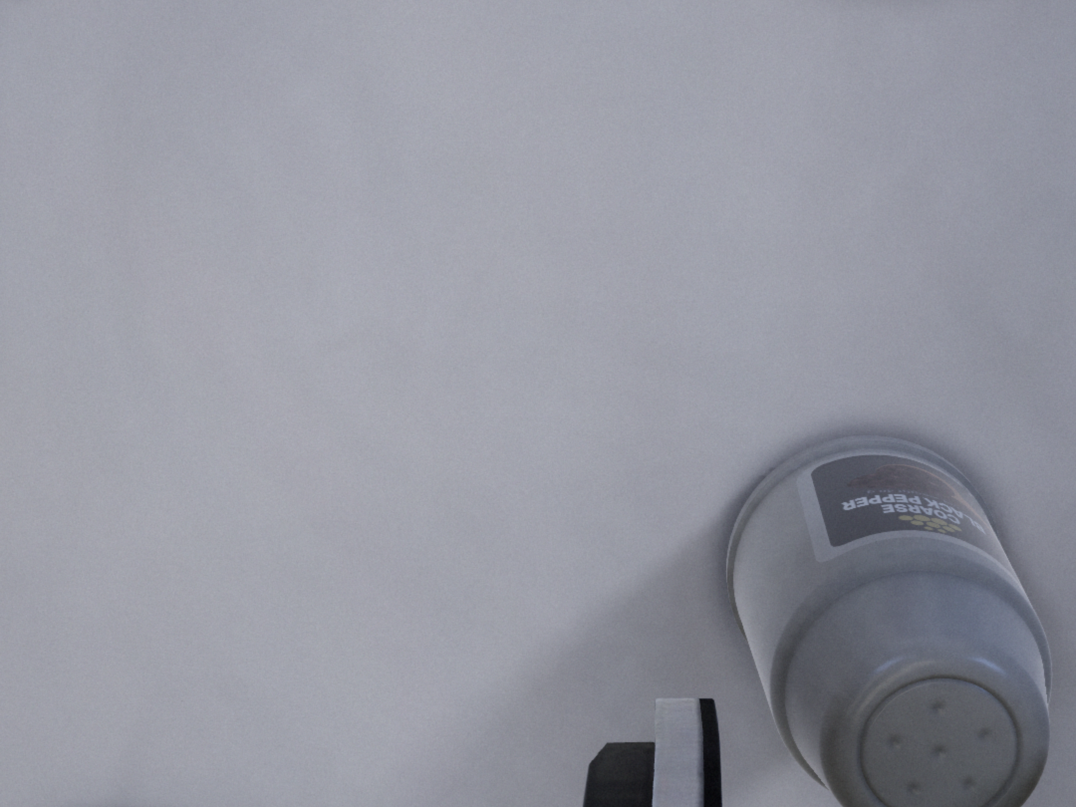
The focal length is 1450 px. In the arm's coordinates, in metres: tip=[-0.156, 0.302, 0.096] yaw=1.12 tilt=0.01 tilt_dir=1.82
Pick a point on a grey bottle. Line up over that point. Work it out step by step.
Grey bottle: at (910, 612)
Spot straight below the gripper: (948, 731)
Offset right in the image ≈ -0.004 m
Offset up in the image ≈ 0.013 m
Image right, in the arm's axes = (cos(yaw), sin(yaw)) = (cos(1.12), sin(1.12)) = (0.436, 0.900)
Image up, in the arm's axes = (-sin(yaw), cos(yaw)) = (-0.900, 0.436)
Move = offset right * image right + offset up * image up = -0.004 * (0.436, 0.900) + 0.013 * (-0.900, 0.436) = (-0.013, 0.002) m
Target = tip + move = (-0.156, 0.302) + (-0.013, 0.002) = (-0.169, 0.304) m
Distance to move = sqrt((-0.013)^2 + 0.002^2) = 0.013 m
Lined up already (within 0.02 m)? 0.013 < 0.02, so yes
